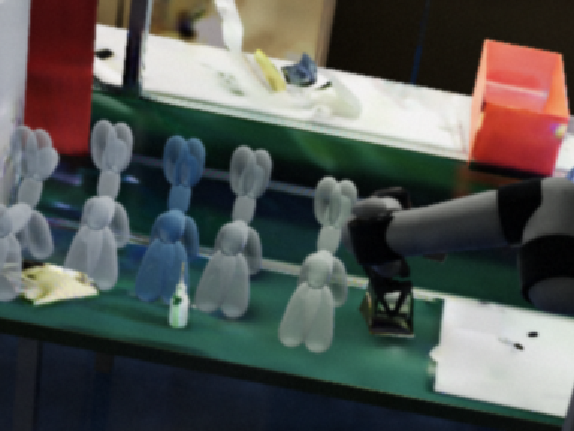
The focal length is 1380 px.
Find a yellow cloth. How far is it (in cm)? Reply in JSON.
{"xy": [41, 288], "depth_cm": 238.9}
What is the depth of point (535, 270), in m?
1.803
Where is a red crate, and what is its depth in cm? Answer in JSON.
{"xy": [504, 118], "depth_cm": 312.9}
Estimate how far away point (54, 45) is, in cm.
278.8
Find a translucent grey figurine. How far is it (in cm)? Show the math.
Location: (91, 250)
Edges: (89, 282), (123, 123)
Size in the image = √((123 − 89)² + (282 − 123)²) = 163 px
True size ≈ 29.0 cm
Distance from the camera = focal length × true size ÷ size in the image = 1380 × 29.0 ÷ 163 = 245.5 cm
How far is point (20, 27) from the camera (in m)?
2.457
